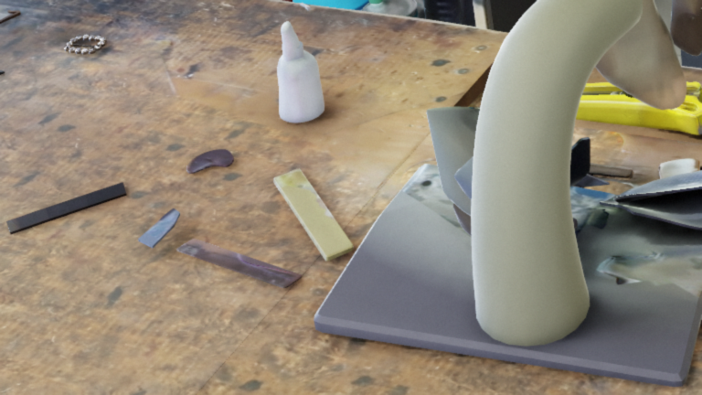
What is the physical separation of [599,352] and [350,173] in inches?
10.60

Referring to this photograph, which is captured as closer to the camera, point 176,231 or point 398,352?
point 398,352

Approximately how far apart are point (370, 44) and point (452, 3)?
160.3 centimetres

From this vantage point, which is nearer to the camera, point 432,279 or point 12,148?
point 432,279

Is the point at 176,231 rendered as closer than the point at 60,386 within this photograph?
No

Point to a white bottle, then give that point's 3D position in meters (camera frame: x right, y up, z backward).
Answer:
(292, 98), at (-0.039, 0.067, -1.255)

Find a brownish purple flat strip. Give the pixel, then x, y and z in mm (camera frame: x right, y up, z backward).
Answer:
(200, 249), at (-94, -32, -1158)

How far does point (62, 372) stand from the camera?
3.538 ft

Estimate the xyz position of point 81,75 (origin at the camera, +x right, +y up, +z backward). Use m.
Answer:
(-0.200, 0.091, -1.378)

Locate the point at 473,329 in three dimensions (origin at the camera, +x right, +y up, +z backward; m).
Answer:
(0.068, -0.073, -1.028)

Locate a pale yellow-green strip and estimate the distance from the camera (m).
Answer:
(300, 187), 1.195 m

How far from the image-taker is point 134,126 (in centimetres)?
130.2

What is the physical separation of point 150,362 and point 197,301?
2.33 inches

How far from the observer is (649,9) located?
100.7cm

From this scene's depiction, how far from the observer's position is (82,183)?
125.0cm

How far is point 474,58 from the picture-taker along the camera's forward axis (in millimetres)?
1306

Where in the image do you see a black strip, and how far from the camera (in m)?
(116,190), 1.231 m

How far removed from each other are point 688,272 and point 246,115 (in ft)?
1.23

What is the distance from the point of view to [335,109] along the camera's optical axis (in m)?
1.28

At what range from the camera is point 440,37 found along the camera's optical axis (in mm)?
1338

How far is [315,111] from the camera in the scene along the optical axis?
4.152 ft
